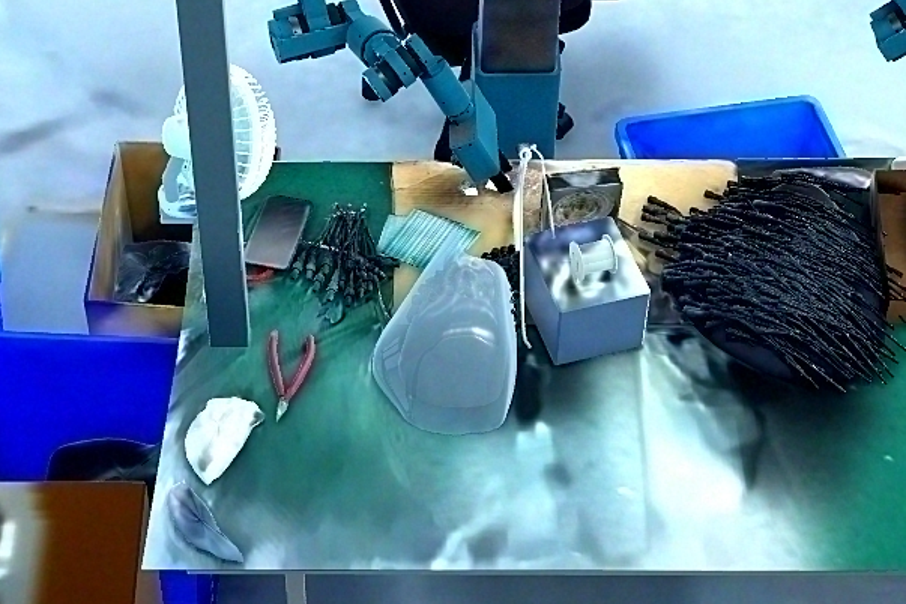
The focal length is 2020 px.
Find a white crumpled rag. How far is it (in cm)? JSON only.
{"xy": [230, 415], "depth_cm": 290.8}
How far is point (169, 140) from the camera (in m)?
3.10
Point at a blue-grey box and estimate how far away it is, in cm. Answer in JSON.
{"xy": [576, 287], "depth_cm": 292.9}
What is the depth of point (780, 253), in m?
3.04
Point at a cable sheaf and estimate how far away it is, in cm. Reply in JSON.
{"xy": [857, 272], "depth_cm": 303.2}
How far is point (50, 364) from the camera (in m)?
3.62
